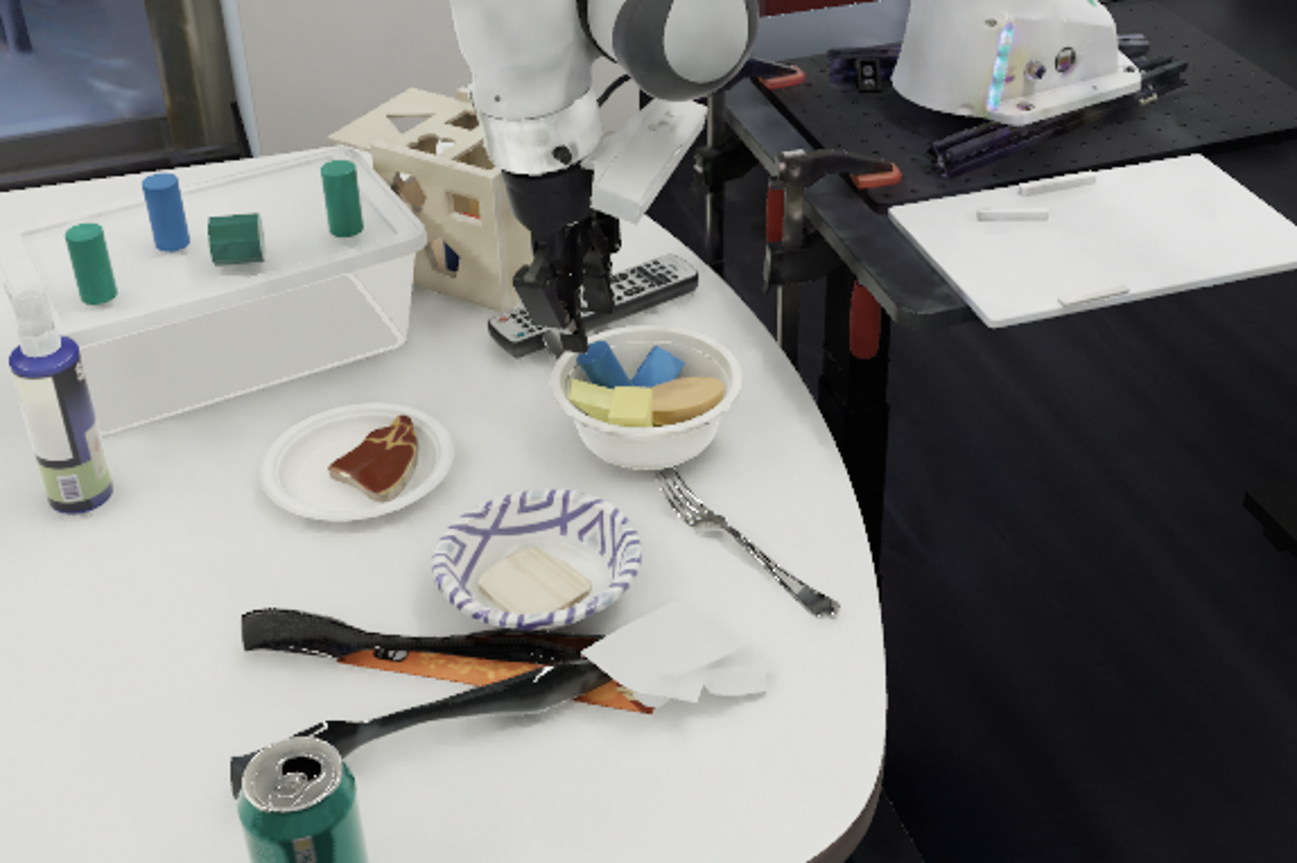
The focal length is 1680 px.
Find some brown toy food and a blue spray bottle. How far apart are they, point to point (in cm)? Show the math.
Brown toy food: at (380, 477), depth: about 132.4 cm
Blue spray bottle: at (57, 396), depth: about 125.4 cm
Offset in the image plane: about 23.7 cm
Depth offset = 132.4 - 125.4 = 7.0 cm
Total distance = sqrt(offset in the image plane^2 + depth offset^2) = sqrt(23.7^2 + 7.0^2) = 24.7 cm
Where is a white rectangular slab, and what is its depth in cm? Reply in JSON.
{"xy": [1074, 254], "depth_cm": 132.8}
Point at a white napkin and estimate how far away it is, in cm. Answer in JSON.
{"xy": [674, 667], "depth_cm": 111.6}
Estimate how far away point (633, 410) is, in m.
1.30
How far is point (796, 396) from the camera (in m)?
1.44
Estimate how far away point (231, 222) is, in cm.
138.1
